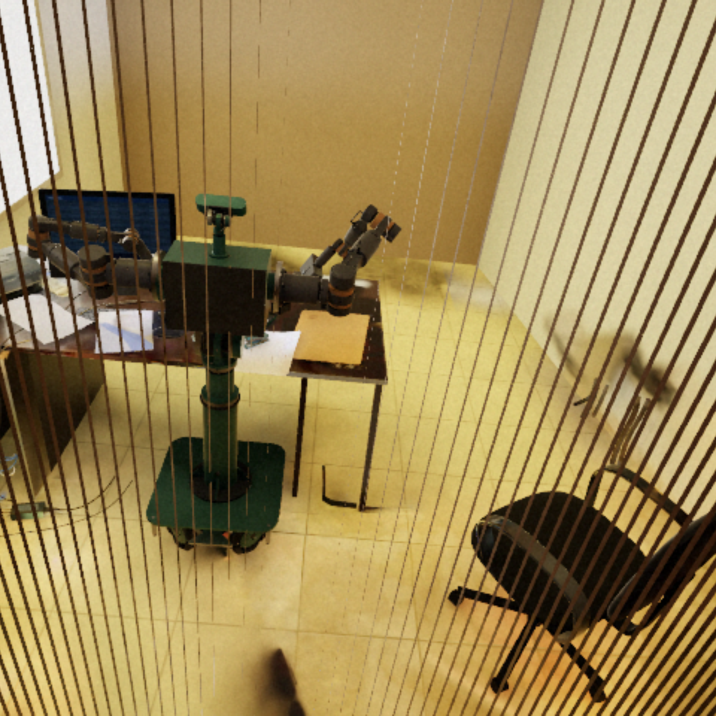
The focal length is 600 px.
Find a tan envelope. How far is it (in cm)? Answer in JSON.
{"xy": [339, 342], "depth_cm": 248.3}
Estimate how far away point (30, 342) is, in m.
2.271
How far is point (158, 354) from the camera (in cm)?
229.2
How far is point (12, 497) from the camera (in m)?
1.220
